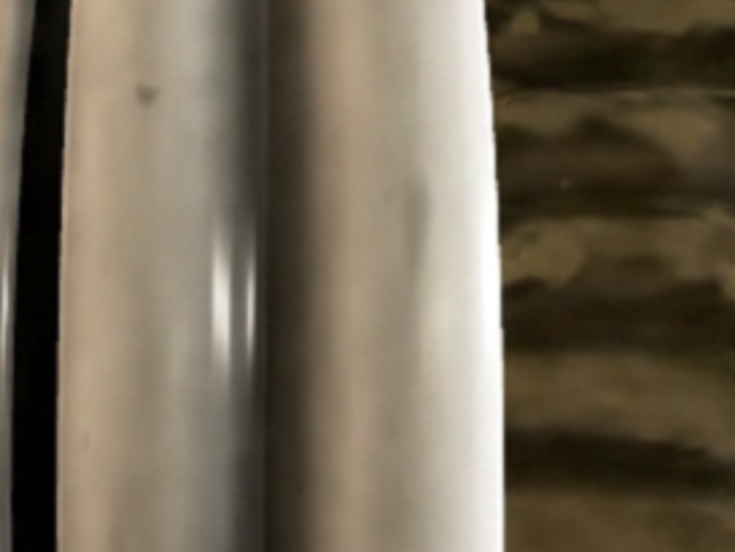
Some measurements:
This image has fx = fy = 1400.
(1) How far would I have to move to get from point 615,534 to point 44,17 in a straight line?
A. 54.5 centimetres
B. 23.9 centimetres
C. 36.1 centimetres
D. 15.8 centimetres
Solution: C
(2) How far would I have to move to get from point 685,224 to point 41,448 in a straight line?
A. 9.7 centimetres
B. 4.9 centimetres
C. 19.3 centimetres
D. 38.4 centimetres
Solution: D
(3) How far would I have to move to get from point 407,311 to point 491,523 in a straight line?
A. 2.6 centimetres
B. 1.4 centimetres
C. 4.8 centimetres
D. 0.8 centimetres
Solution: A
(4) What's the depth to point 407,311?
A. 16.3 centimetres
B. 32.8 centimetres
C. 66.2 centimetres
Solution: A
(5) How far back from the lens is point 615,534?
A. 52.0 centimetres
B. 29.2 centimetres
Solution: A
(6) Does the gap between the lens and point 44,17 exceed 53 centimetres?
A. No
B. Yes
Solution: A
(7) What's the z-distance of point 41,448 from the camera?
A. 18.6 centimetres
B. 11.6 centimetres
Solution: A
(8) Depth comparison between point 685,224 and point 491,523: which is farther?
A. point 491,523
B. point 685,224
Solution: B
